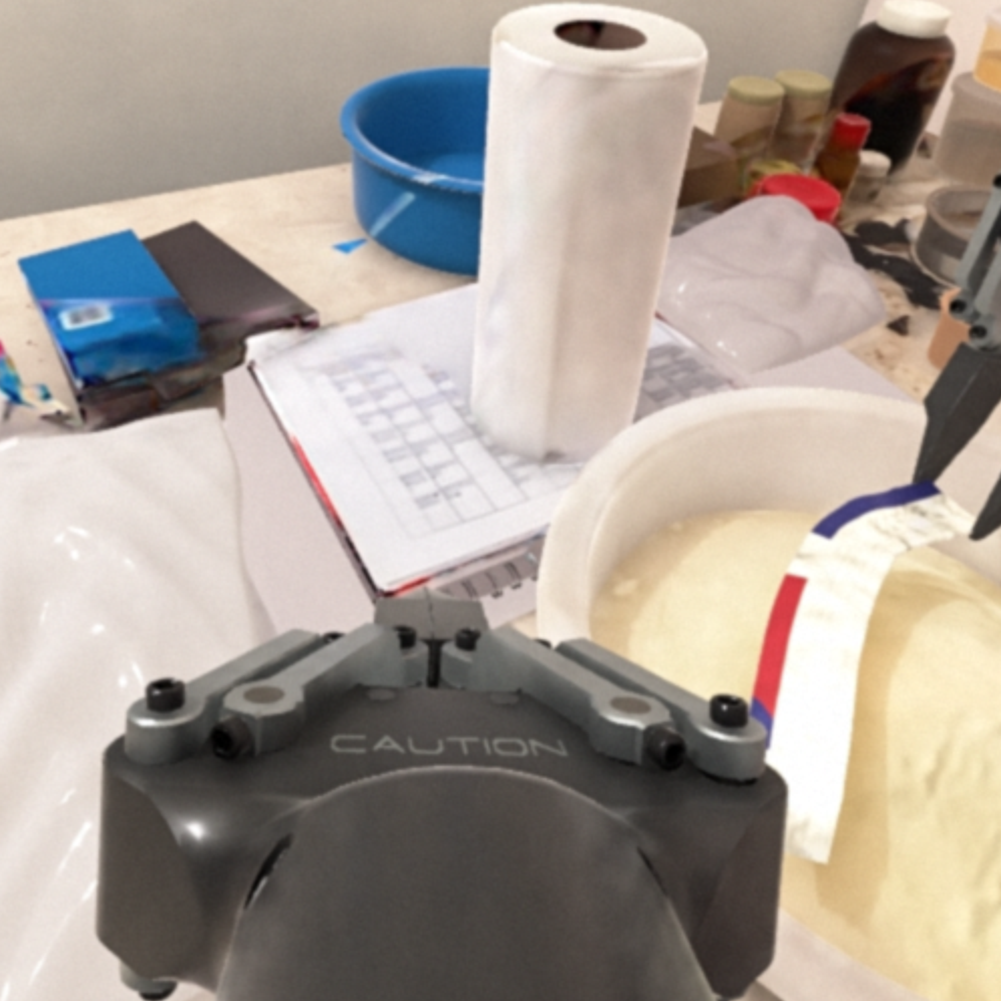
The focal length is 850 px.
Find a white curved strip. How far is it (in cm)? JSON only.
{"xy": [859, 543], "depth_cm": 30.6}
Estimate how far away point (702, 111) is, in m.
0.977
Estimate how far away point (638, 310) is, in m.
0.446
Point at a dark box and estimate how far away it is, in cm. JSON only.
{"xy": [246, 312], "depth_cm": 57.4}
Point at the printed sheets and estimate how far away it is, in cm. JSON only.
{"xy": [433, 509], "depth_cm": 46.8}
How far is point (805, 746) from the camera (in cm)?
25.7
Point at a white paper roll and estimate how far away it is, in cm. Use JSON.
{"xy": [597, 83], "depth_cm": 36.3}
